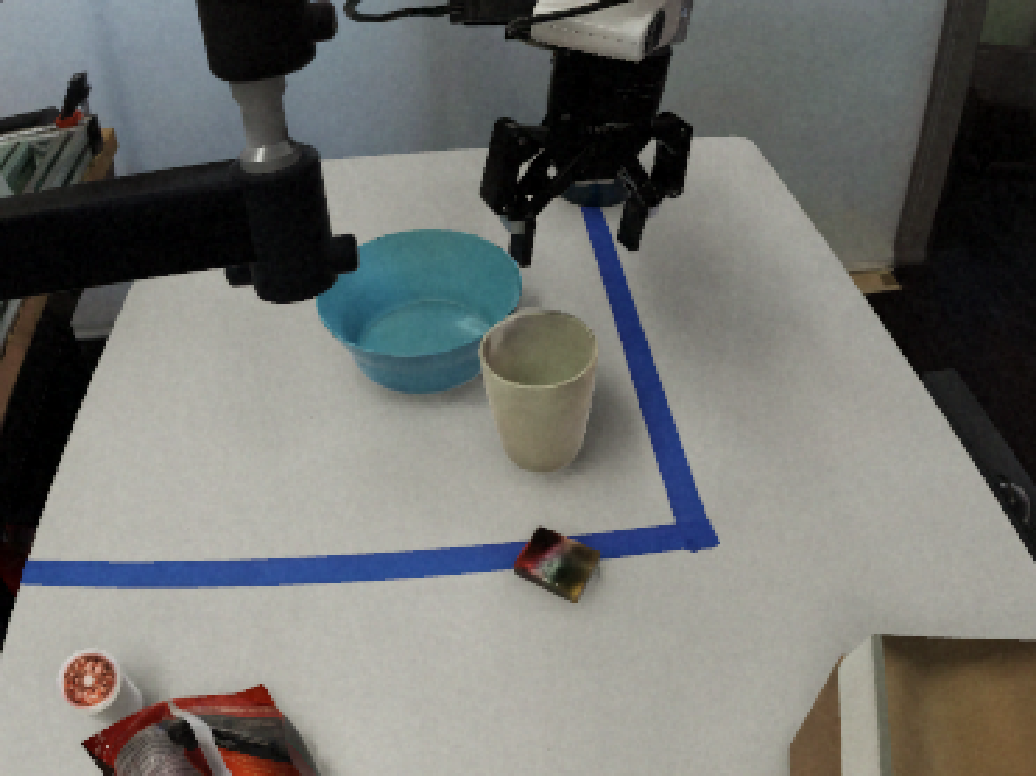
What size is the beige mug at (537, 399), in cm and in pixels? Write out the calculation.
True span ~ 12.0 cm
Endpoints: (537, 307), (537, 471)
Span in the image = 471 - 307 = 164 px
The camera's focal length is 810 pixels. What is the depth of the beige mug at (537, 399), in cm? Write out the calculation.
Depth = focal length * true span / span in the image = 810 * 12.0 / 164 = 59.3 cm
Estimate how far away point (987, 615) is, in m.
0.496
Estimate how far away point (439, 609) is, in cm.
49.5
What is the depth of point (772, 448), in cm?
62.4
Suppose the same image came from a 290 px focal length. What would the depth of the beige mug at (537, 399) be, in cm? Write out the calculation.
Depth = focal length * true span / span in the image = 290 * 12.0 / 164 = 21.2 cm
